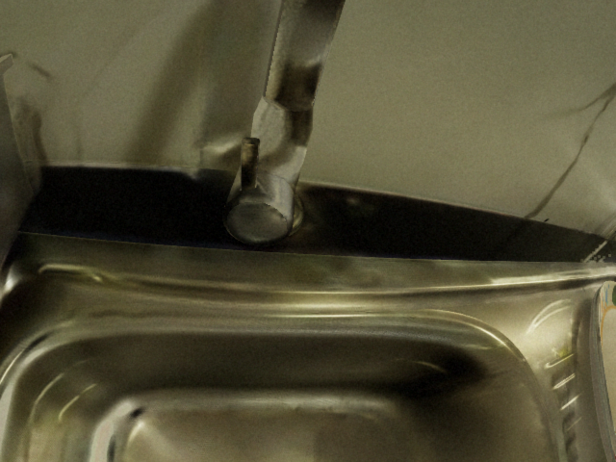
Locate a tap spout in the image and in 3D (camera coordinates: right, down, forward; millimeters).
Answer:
(301, 80), at (-3, -71, 122)

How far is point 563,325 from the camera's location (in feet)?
0.687

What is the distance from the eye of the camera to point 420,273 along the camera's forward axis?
202 millimetres

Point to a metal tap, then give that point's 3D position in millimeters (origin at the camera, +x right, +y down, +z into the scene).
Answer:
(246, 215), at (-31, -8, 142)

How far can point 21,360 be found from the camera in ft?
0.332

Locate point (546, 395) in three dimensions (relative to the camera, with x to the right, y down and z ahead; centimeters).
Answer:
(20.4, 14.1, 15.6)

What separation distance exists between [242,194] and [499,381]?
0.847ft

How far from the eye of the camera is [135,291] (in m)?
0.150

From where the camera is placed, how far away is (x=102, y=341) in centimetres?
14.9

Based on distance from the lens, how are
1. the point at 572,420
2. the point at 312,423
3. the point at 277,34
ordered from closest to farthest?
the point at 277,34 < the point at 572,420 < the point at 312,423

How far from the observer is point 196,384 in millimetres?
247

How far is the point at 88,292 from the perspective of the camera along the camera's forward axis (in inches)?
5.54

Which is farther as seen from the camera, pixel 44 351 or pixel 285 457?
pixel 285 457

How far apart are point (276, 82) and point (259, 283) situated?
0.113m

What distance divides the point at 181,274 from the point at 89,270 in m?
0.063

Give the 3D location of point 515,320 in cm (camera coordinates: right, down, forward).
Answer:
(18.6, 8.1, 20.1)

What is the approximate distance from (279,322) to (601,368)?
1.051 feet

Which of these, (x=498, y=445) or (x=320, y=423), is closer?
(x=498, y=445)

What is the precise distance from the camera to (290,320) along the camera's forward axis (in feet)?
0.556
